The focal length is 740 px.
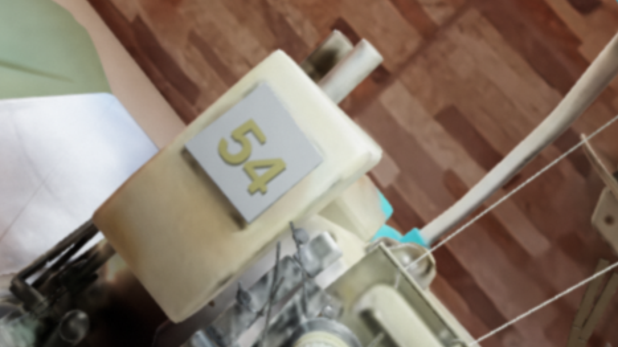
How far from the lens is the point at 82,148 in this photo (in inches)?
14.83

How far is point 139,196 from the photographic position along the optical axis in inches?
9.28

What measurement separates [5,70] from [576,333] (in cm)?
44.2

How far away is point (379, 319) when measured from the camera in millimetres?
243

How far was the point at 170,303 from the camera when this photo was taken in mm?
238

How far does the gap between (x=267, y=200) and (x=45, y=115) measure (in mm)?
194

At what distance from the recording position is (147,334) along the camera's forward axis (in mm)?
268

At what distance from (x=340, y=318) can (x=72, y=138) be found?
195 mm

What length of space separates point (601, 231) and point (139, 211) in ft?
1.233

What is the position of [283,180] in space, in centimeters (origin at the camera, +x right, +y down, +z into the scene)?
(-0.8, 0.2, 22.5)

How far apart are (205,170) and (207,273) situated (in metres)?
0.033

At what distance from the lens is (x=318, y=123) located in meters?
0.229

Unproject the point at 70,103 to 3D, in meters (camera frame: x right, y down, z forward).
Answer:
(-0.127, -0.037, 0.395)

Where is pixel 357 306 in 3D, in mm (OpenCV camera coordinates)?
(16, 44, 245)

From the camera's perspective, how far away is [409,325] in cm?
24.1

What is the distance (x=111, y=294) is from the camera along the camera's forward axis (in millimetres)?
272

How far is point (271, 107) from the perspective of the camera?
0.745 ft

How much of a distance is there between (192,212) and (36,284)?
79 mm
